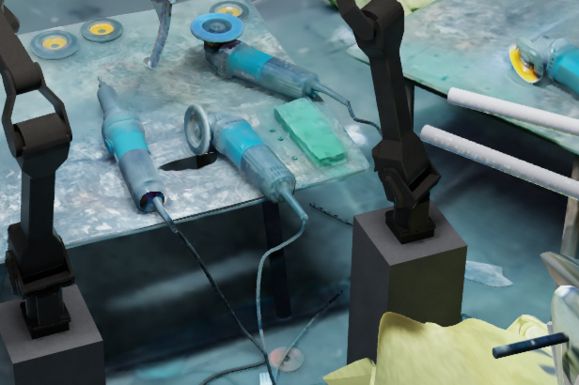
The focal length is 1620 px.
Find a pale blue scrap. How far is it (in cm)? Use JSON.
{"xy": [482, 271], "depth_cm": 311.6}
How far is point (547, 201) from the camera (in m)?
3.31
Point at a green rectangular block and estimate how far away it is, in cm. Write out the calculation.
Pixel: (323, 148)
Opposite edges: (296, 146), (328, 120)
Span in pixels = √((328 - 296)² + (146 - 120)²) = 41 px
Physical span ≈ 7.6 cm
Depth = focal length · physical span / span in pixels = 1620 · 7.6 / 41 = 300.3 cm
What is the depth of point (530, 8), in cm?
316.5
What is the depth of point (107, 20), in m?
3.20
